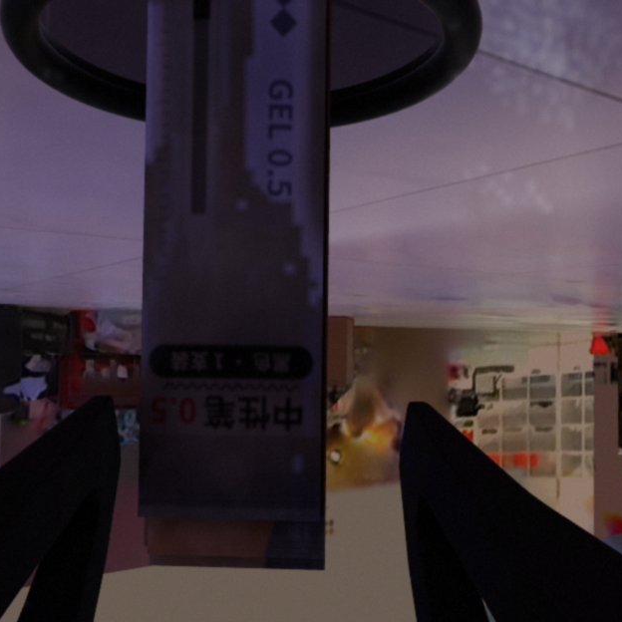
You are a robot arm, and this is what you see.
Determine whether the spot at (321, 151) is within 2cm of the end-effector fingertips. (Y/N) N
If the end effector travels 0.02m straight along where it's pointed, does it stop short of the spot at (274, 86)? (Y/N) Y
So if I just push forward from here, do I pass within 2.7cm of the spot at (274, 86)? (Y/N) N
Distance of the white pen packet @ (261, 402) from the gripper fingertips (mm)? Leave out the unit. 6
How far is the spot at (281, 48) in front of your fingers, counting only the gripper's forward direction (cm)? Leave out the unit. 4.0
